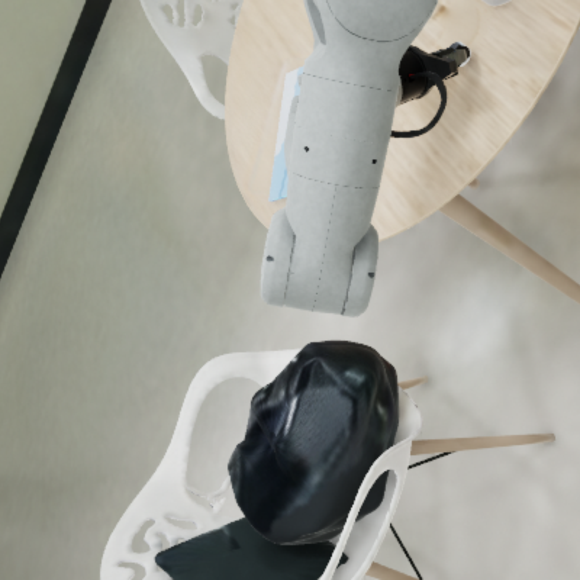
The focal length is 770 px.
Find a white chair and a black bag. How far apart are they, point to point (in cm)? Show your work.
White chair: pixel (170, 471), depth ≈ 175.2 cm
Black bag: pixel (313, 450), depth ≈ 148.6 cm
Difference across the image ≈ 37.1 cm
Depth difference = 175.2 - 148.6 = 26.6 cm
Total distance = √(difference across the image² + depth difference²) = √(37.1² + 26.6²) = 45.7 cm
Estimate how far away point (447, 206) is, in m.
1.416
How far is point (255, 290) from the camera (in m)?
2.870
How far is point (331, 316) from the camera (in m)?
2.535
